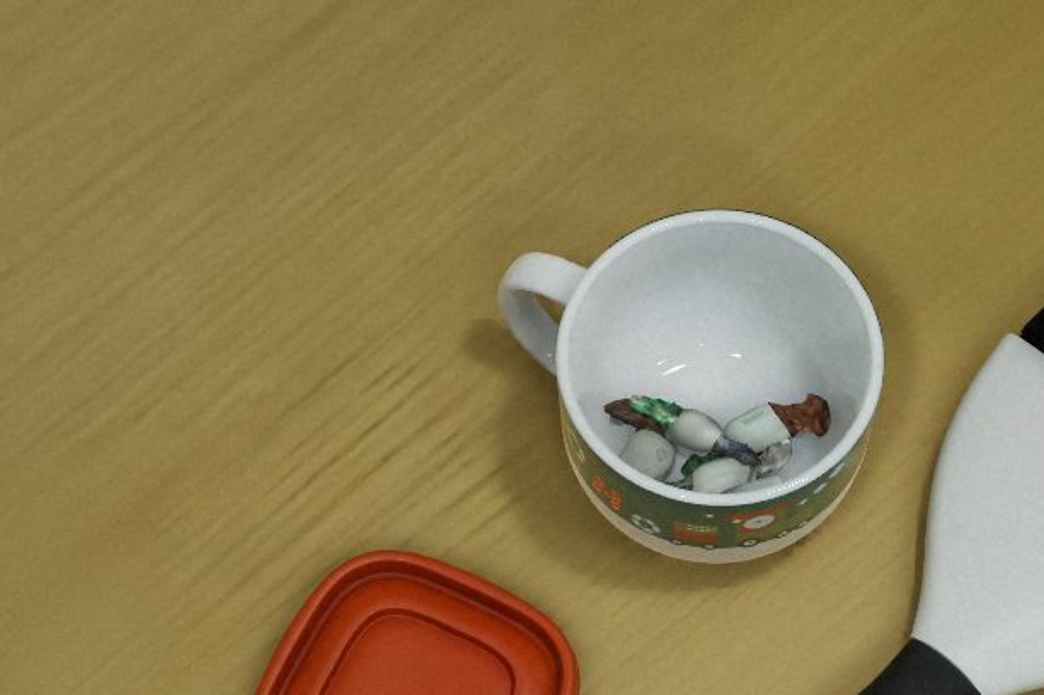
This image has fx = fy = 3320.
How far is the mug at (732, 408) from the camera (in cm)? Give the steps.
Real size ~ 13.1 cm
Edge pixels: (647, 223), (794, 541)
Size in pixels = sqrt((794 - 647)**2 + (541 - 223)**2) = 350 px
Depth = focal length * real size / size in pixels = 3320 * 13.1 / 350 = 124.3 cm
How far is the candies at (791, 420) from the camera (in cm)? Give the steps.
Real size ~ 4.0 cm
Edge pixels: (729, 436), (829, 411)
Size in pixels = sqrt((829 - 729)**2 + (436 - 411)**2) = 103 px
Depth = focal length * real size / size in pixels = 3320 * 4.0 / 103 = 128.9 cm
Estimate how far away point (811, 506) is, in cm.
122.4
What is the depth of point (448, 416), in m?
1.303
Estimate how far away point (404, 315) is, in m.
1.320
